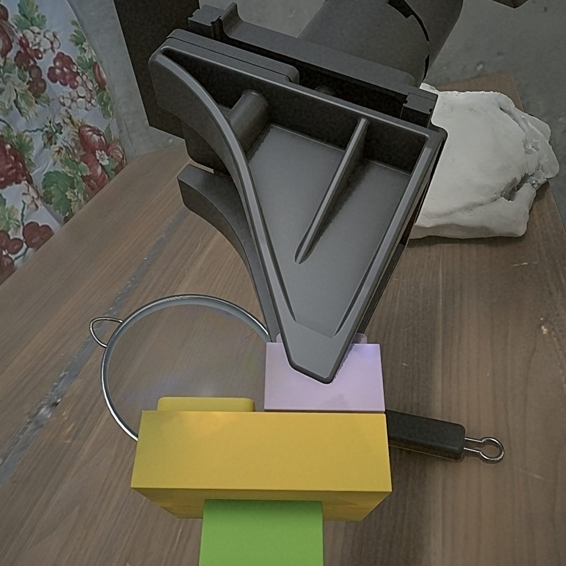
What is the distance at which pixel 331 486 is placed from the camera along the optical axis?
12.7 centimetres

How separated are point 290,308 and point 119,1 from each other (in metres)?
0.157

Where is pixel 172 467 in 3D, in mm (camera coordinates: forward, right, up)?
(130, -27, -46)

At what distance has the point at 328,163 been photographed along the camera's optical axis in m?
0.171

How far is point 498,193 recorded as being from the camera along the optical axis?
0.469 m

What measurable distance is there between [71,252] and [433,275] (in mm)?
549

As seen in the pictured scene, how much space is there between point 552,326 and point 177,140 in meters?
0.876

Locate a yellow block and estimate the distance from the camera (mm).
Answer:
(280, 486), 127 mm

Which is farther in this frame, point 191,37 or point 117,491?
point 117,491

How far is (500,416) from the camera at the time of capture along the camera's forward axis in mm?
340

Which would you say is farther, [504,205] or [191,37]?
[504,205]

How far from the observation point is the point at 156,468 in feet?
0.425

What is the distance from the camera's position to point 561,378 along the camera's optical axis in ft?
1.147

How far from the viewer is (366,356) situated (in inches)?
5.68

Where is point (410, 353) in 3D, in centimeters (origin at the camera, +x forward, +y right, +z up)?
(40.9, 10.0, -5.5)

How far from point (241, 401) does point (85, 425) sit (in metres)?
0.365

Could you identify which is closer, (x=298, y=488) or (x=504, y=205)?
(x=298, y=488)

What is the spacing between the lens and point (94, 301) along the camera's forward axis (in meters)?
0.636
